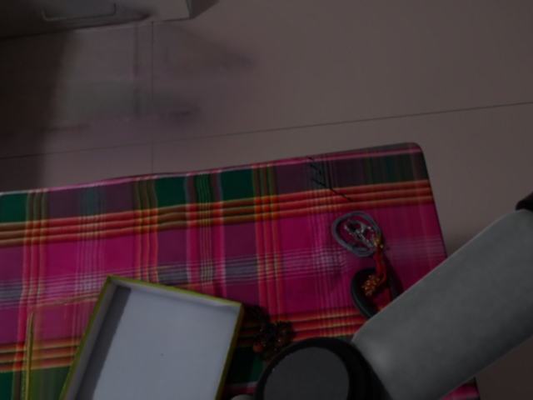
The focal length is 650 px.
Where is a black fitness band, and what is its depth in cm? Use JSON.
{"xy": [364, 307], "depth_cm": 70.5}
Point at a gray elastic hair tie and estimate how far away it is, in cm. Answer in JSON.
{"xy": [351, 249], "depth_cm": 74.0}
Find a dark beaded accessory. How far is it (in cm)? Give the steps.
Location: (279, 338)
Opposite edges: (257, 333), (289, 328)
Span in the image = sqrt((289 - 257)**2 + (333 - 328)**2) = 32 px
Physical span ~ 3.5 cm
Depth = focal length * physical span / span in the image = 650 * 3.5 / 32 = 71.1 cm
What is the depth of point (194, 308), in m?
0.73
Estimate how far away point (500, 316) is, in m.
0.32
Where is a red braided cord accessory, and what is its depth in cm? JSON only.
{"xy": [373, 283], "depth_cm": 71.6}
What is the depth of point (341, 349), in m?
0.33
